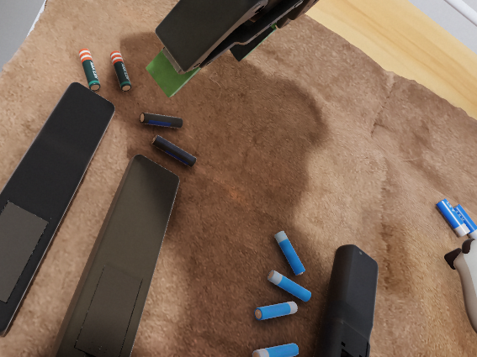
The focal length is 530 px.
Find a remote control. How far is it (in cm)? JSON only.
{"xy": [135, 204], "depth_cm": 41.6}
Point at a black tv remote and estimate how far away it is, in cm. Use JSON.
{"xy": [62, 140], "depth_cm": 40.9}
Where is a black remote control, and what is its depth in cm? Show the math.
Pixel: (347, 310)
Opposite edges: (316, 344), (370, 350)
Size in the image = √((370 - 316)² + (350 - 344)²) = 54 px
Real size ≈ 5.0 cm
Depth = focal length · real size / size in the image = 530 · 5.0 / 54 = 49.1 cm
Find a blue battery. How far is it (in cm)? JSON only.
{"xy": [270, 312], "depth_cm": 44.4}
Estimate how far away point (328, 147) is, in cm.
65.1
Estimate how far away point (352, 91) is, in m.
0.723
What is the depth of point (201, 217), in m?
0.474
